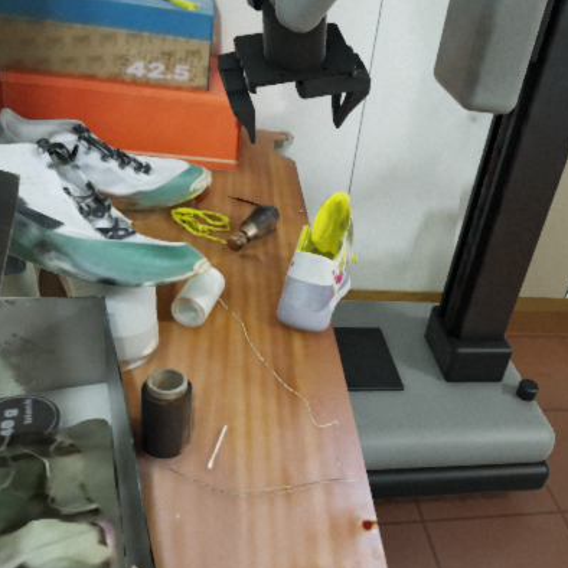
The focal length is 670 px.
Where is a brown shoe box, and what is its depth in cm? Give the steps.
Pixel: (92, 54)
Edge pixels: (93, 78), (98, 29)
Size in pixels = √((98 − 93)² + (78 − 29)²) = 49 px
Physical size ≈ 7.6 cm
Depth = focal length × physical size ÷ size in pixels = 670 × 7.6 ÷ 49 = 103.9 cm
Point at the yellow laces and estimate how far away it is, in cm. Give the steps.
Pixel: (198, 229)
Edge pixels: (170, 211), (229, 231)
Size in pixels = √((229 − 170)² + (231 − 211)²) = 62 px
Physical size ≈ 9.5 cm
Depth = focal length × physical size ÷ size in pixels = 670 × 9.5 ÷ 62 = 102.7 cm
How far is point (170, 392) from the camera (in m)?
0.589
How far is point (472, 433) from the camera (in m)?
1.241
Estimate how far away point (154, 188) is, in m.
0.979
